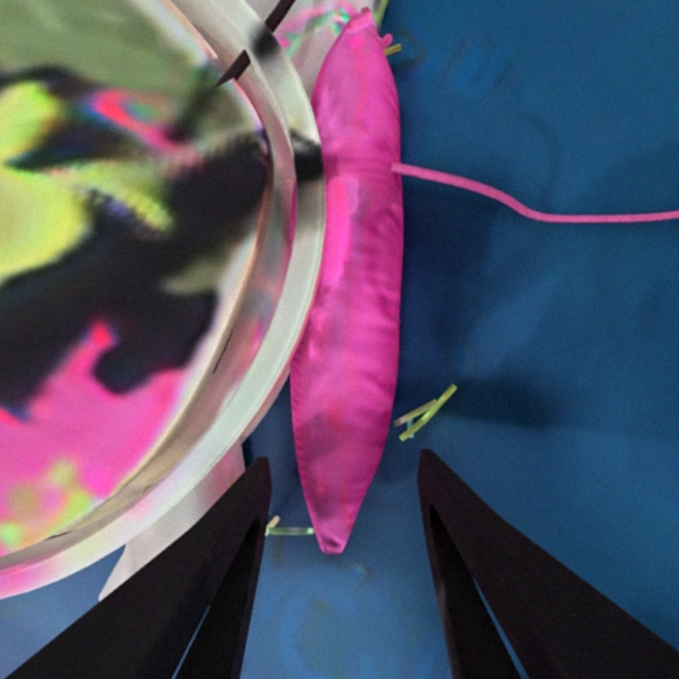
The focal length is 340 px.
the point at column 309, row 367 z-depth - 97 mm
distance from the point at column 309, row 367 to the point at column 200, row 172 - 57 mm
the point at column 200, row 172 vs the point at column 290, row 198 closest - The point at column 200, row 172
lens-to-pink yarn strand seen at column 447, row 180 distance - 94 mm
depth at the point at column 170, row 487 - 84 mm
